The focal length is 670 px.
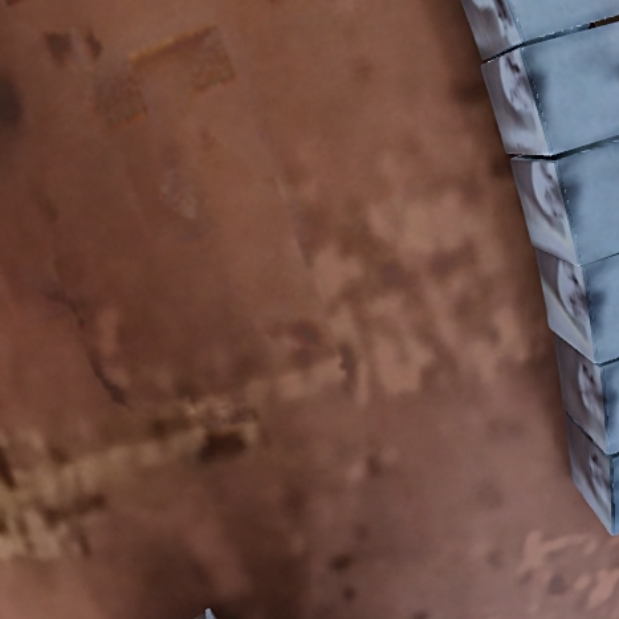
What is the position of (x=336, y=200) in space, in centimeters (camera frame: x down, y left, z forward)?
(-2.6, -0.7, 15.9)

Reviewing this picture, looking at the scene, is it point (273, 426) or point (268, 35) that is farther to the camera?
point (273, 426)

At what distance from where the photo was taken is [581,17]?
120 mm

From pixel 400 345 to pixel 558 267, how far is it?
44mm

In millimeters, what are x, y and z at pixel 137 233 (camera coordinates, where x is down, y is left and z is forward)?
(-19, 43, 160)

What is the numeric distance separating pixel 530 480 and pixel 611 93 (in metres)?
0.105

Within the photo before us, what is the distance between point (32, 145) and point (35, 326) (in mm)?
48

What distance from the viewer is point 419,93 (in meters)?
0.153

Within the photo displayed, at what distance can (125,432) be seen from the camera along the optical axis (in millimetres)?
173

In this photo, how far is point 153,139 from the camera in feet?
0.508

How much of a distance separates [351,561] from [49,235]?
0.123 metres

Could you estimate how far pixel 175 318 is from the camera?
16.6 centimetres

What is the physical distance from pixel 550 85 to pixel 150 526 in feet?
0.500

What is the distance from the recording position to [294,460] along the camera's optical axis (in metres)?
0.175

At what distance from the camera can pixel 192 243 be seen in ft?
0.528

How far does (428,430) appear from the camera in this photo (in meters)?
0.174

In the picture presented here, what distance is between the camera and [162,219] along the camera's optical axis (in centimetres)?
16.0

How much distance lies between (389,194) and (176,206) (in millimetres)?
52

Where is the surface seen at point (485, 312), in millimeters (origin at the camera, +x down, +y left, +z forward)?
(1, -45, 166)
